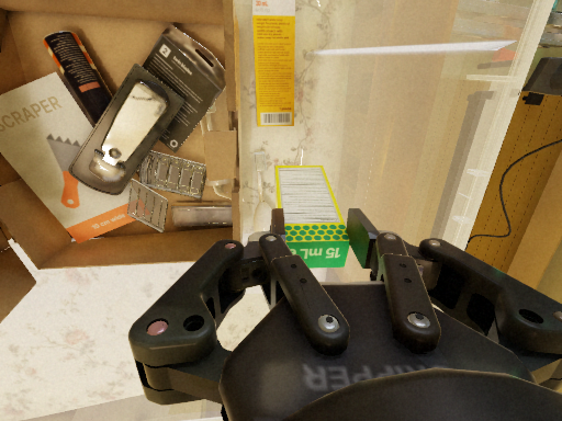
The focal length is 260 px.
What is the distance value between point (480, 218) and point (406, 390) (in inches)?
73.27

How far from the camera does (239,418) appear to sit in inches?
2.29

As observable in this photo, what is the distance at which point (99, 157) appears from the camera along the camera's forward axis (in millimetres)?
309

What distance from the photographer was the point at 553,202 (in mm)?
1465

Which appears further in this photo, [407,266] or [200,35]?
[200,35]

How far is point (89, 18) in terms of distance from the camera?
0.30 metres

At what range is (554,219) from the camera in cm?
146.4

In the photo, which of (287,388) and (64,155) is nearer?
(287,388)

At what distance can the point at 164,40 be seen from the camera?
0.996 ft

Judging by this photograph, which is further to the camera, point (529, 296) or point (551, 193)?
point (551, 193)

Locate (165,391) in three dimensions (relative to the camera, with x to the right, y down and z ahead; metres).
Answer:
(-0.034, 0.054, 0.078)

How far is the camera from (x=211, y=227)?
42.6 cm

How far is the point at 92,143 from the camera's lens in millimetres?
306

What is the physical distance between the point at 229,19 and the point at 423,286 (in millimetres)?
267

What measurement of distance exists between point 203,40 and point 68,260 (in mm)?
326

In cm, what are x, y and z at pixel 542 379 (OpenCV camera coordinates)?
(7.9, 5.1, 8.0)

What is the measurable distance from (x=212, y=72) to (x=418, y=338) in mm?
334
